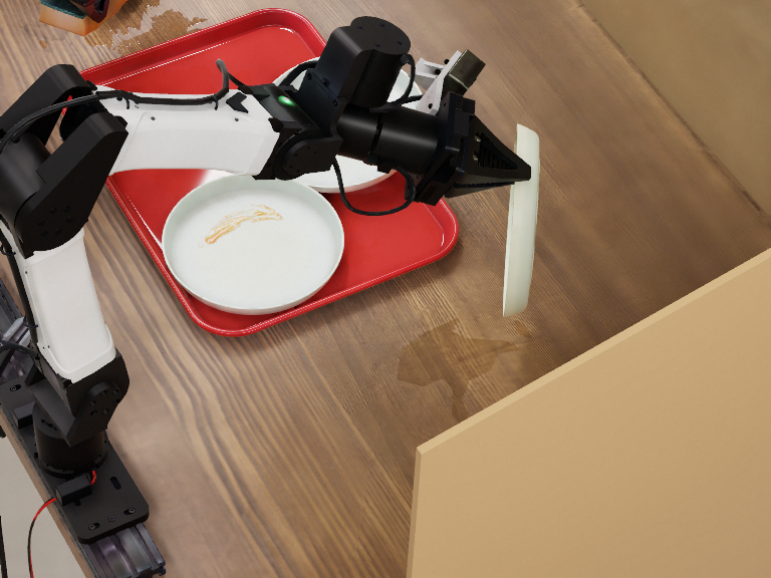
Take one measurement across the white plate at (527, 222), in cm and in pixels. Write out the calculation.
True size ≈ 17.4 cm
Edge pixels: (515, 313), (529, 128)
Size in the image = √((529 - 515)² + (313 - 128)²) = 186 px
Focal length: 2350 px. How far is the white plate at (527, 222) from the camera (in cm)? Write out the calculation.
Distance = focal length × true size / size in the image = 2350 × 17.4 / 186 = 219.8 cm
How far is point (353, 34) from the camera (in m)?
2.034
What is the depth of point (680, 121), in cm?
253.3
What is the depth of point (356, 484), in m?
2.214
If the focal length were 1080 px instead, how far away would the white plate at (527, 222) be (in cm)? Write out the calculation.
Distance = focal length × true size / size in the image = 1080 × 17.4 / 186 = 101.0 cm
